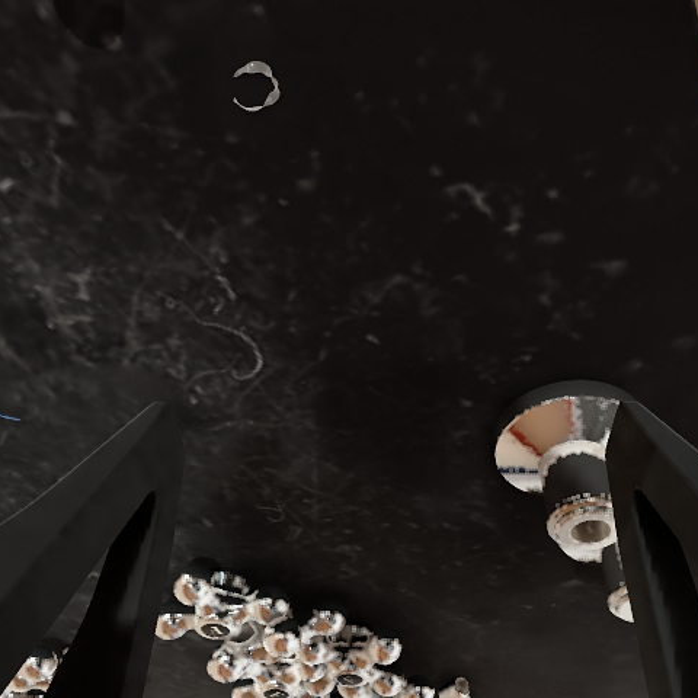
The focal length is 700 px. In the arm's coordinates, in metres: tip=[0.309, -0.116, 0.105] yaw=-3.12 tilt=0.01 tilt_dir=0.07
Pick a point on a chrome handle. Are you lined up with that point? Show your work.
Chrome handle: pixel (345, 659)
Where the gripper would land: (399, 177)
Gap right in the image ≈ -0.025 m
Gap up in the image ≈ -0.245 m
Image right, in the arm's axes = (cos(yaw), sin(yaw)) = (cos(-3.12), sin(-3.12)) = (-1.000, -0.022)
Image up, in the arm's axes = (-sin(yaw), cos(yaw)) = (0.022, -1.000)
Move = gap right · image right + gap up · image up = -0.025 · (-1.000, -0.022) + (-0.245) · (0.022, -1.000) = (0.020, 0.246) m
New position = tip + move = (0.309, -0.116) + (0.020, 0.246) = (0.329, 0.130) m
Distance to move = √(0.020² + 0.246²) = 0.247 m
Lined up (within 0.02 m)? 0.247 ≥ 0.02, so no
